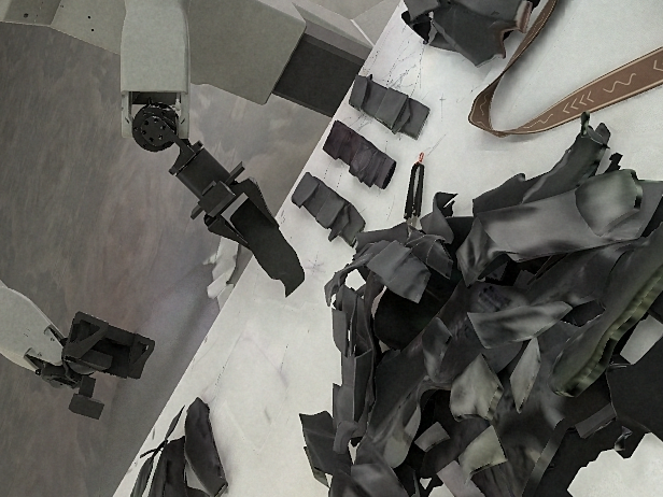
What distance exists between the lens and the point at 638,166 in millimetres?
944

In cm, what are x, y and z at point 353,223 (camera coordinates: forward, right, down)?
(134.8, 3.0, -3.4)

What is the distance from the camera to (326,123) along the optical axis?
3159 millimetres

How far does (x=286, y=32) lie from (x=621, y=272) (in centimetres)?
92.9

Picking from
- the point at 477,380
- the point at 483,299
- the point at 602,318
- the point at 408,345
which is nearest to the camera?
the point at 602,318

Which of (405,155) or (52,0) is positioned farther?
(52,0)

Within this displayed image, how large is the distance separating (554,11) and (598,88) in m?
0.15

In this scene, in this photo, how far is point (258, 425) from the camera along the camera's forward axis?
1426mm

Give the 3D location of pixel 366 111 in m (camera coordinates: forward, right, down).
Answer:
(1.398, 0.049, -0.194)

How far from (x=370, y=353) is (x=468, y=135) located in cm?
28.9

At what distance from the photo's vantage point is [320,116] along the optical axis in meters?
3.21

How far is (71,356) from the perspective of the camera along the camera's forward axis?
140.0 cm

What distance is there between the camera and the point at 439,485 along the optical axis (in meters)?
1.05

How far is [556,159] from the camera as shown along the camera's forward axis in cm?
104.4

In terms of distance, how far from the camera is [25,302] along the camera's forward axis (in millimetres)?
1550

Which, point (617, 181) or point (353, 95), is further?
point (353, 95)

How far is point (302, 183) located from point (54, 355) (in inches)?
18.39
